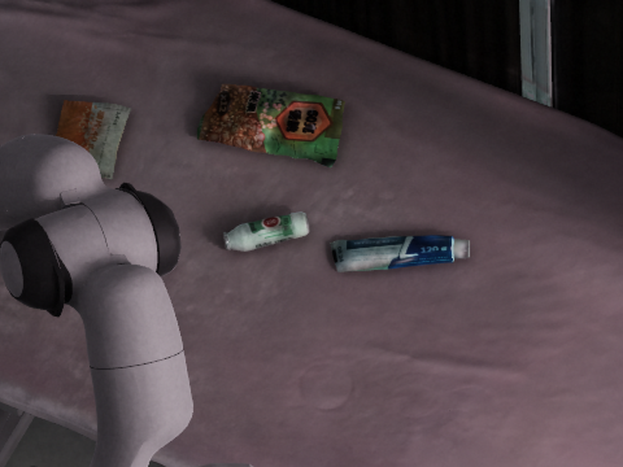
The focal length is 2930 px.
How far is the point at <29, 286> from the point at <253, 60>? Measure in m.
0.94 m

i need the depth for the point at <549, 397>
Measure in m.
3.86 m

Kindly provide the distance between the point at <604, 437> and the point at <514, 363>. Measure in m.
0.16 m

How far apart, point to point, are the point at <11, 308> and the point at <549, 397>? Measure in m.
0.75 m

